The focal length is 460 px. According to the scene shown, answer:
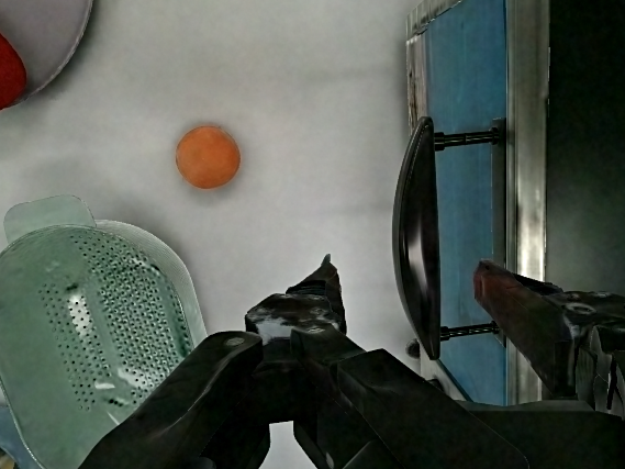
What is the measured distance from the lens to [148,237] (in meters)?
0.41

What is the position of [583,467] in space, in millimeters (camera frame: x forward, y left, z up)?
(70, -40, -35)

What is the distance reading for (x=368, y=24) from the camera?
0.42 meters

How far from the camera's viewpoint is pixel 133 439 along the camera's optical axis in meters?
0.07

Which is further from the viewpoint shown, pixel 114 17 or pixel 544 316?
pixel 114 17

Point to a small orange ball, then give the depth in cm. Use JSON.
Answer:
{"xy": [196, 151], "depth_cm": 41.1}

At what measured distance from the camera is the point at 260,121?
0.44m

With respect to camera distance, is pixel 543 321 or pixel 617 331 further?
pixel 543 321

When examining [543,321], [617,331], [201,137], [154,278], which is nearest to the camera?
[617,331]

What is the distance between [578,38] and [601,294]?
6.11 inches

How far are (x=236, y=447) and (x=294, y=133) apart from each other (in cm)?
37.5

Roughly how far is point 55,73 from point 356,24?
28.1 centimetres

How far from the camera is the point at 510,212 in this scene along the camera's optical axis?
0.26m

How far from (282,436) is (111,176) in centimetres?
33.9

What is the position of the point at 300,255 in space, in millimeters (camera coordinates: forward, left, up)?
(474, 13, -21)

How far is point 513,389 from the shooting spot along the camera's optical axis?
0.932ft

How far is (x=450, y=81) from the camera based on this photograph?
325 millimetres

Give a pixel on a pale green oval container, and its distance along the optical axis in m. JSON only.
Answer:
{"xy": [25, 324], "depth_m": 0.434}

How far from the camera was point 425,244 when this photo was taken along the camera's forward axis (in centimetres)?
26.3
